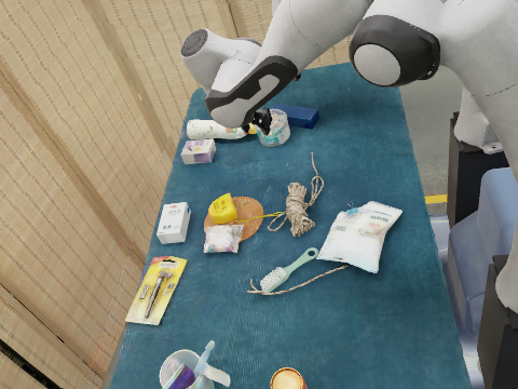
The clear plastic jar at (276, 142) is at a depth of 56.9 inches.
The camera is separated from the white plastic package at (342, 244) by 43.4 inches.
Checking the yellow razor package at (149, 308) against the woven coaster at (247, 211), the one with less depth is the yellow razor package.
The camera sees the green brush at (267, 284) at a depth of 43.5 inches.
